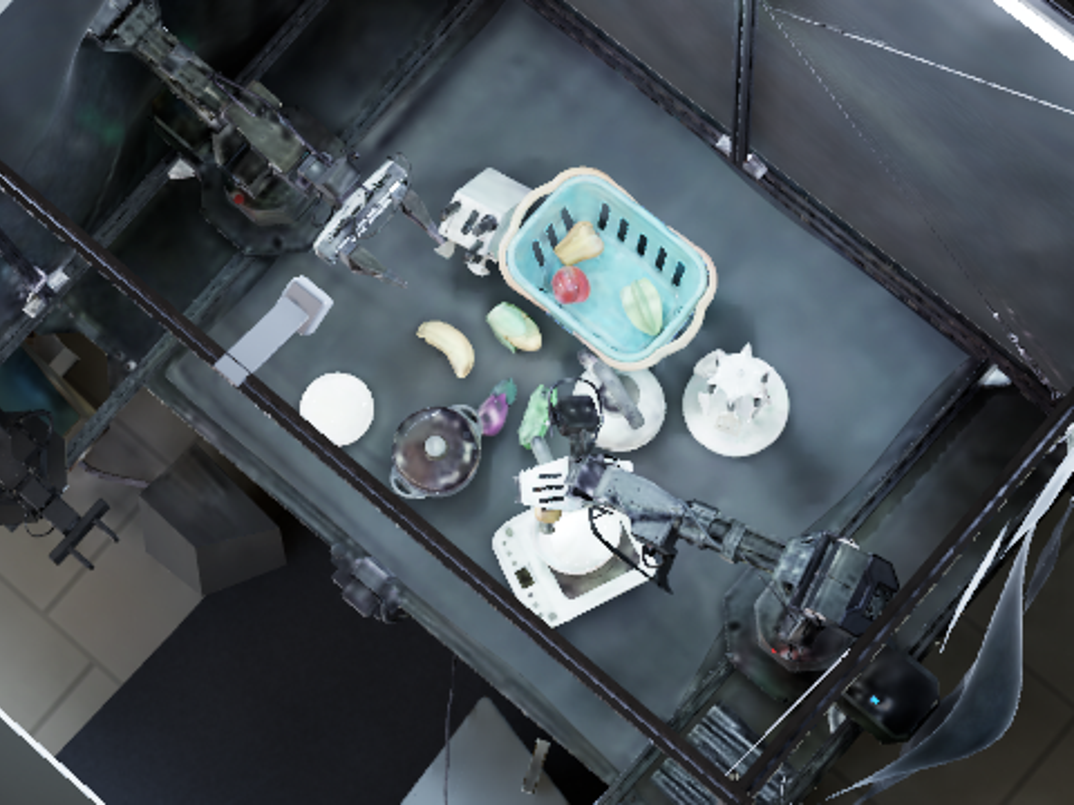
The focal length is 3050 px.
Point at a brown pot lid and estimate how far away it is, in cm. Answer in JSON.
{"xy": [450, 446], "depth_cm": 401.1}
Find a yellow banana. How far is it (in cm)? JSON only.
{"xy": [437, 329], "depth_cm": 408.2}
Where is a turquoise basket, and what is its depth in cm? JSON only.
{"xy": [609, 334], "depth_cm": 408.6}
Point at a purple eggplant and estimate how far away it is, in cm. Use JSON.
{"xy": [488, 408], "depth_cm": 405.2}
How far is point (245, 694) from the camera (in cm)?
480.0
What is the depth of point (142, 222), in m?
4.194
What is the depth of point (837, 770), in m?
4.686
